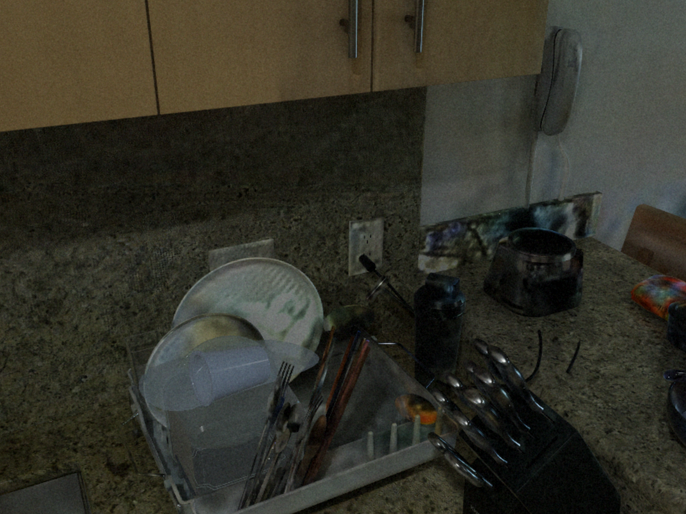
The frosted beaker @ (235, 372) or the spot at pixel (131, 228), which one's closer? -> The frosted beaker @ (235, 372).
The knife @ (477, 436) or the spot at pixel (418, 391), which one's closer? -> The knife @ (477, 436).
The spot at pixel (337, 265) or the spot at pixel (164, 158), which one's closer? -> The spot at pixel (164, 158).
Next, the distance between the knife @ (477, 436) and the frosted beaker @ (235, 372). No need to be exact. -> Around 0.3 m.
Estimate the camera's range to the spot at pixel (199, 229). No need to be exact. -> Around 1.2 m.
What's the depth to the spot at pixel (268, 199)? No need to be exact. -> Around 1.3 m.
